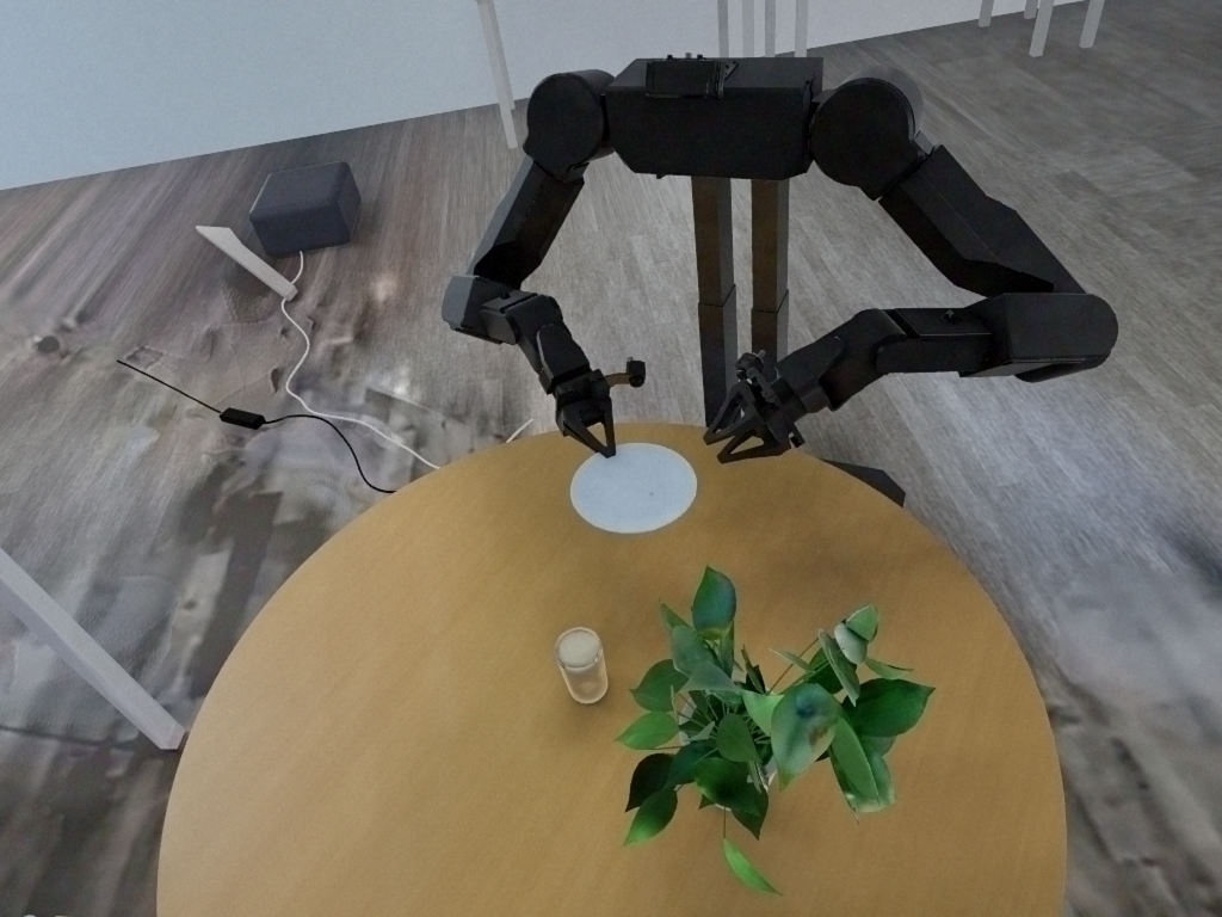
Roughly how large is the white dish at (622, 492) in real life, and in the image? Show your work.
True size ≈ 15.8 cm
Opposite edges: (570, 488), (696, 488)
Size in pixels = 696 − 570 = 126 px
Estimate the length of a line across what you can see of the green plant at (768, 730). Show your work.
True size ≈ 23.1 cm
Opposite edges: (633, 698), (884, 759)
Size in pixels = √((884 − 633)² + (759 − 698)²) = 258 px
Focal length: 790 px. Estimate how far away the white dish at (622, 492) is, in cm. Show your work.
Depth = focal length × true size ÷ size in pixels = 790 × 15.8 ÷ 126 = 99.1 cm
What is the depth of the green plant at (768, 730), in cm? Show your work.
Depth = focal length × true size ÷ size in pixels = 790 × 23.1 ÷ 258 = 70.7 cm
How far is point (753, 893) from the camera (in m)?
0.783
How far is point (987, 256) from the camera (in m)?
0.963
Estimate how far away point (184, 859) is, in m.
0.883
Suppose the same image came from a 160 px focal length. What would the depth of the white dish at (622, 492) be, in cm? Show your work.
Depth = focal length × true size ÷ size in pixels = 160 × 15.8 ÷ 126 = 20.1 cm
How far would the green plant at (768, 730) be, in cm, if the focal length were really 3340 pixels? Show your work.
Depth = focal length × true size ÷ size in pixels = 3340 × 23.1 ÷ 258 = 299.0 cm
